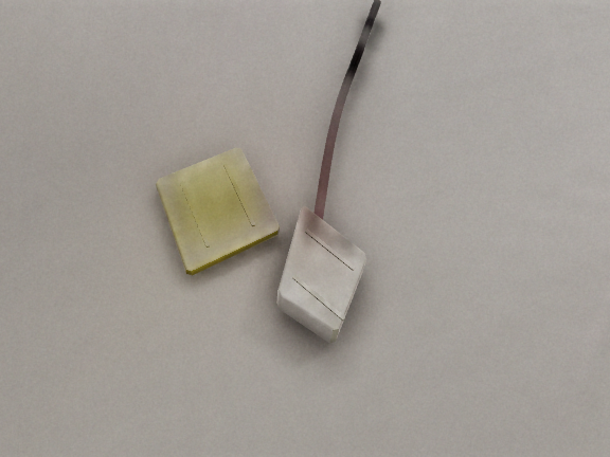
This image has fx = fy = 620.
Prompt: What is the distance between the camera and the yellow-green square block at (x=212, y=213)? Reply in plain English.
Response: The depth of the yellow-green square block at (x=212, y=213) is 5.4 inches.

Prompt: Need to know the nearer one: the point at (x=218, y=43) or the white connector at (x=323, y=306). Reply in plain English.
Response: Comparing how far the point at (x=218, y=43) and the white connector at (x=323, y=306) are from the camera, the nearer is the white connector at (x=323, y=306).

Prompt: When you look at this photo, can you tell me which of the two, the point at (x=146, y=194) or the point at (x=158, y=43), is positioned farther away from the camera that took it? Reply in plain English.
Response: Of the point at (x=146, y=194) and the point at (x=158, y=43), the one sitting further away is the point at (x=158, y=43).

Prompt: Please verify whether the lens is less than 2 inches from the point at (x=288, y=190). (yes/no)
Response: no

Prompt: distance camera the point at (x=180, y=203)
Reply in plain English.
Response: The point at (x=180, y=203) is at a depth of 5.4 inches.

Prompt: Not the pixel distance, the real one: how far is the yellow-green square block at (x=212, y=213) from the white connector at (x=323, y=306)? Reply in plain English.
Response: The real-world distance between the yellow-green square block at (x=212, y=213) and the white connector at (x=323, y=306) is approximately 1.3 inches.

Prompt: Estimate the distance between the camera and the point at (x=198, y=196). Reply in plain English.
Response: From the lens, the point at (x=198, y=196) is about 5.5 inches away.

